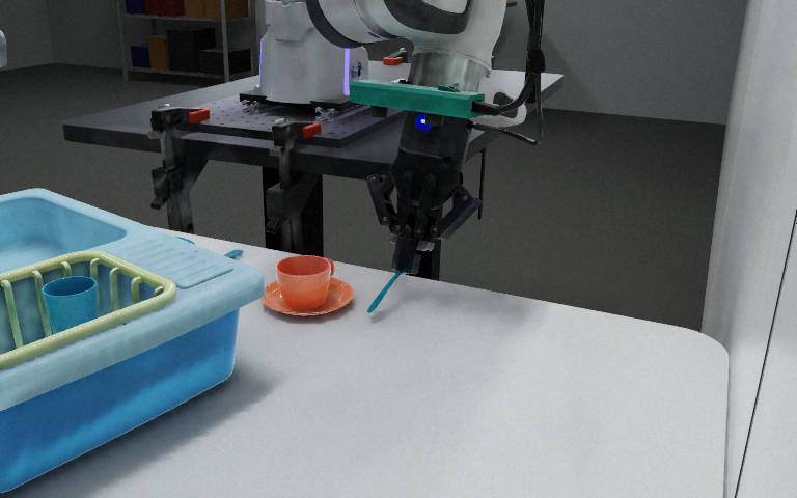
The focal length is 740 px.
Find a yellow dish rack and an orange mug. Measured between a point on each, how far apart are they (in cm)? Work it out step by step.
Yellow dish rack: at (19, 355), depth ~ 48.1 cm
Orange mug: at (306, 293), depth ~ 76.6 cm
Difference in the image plane ~ 15.2 cm
Depth difference = 76.6 - 48.1 = 28.5 cm
Total distance = sqrt(difference in the image plane**2 + depth difference**2) = sqrt(15.2**2 + 28.5**2) = 32.3 cm
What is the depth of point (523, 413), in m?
0.616
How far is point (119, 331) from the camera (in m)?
0.526
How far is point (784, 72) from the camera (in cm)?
66.6
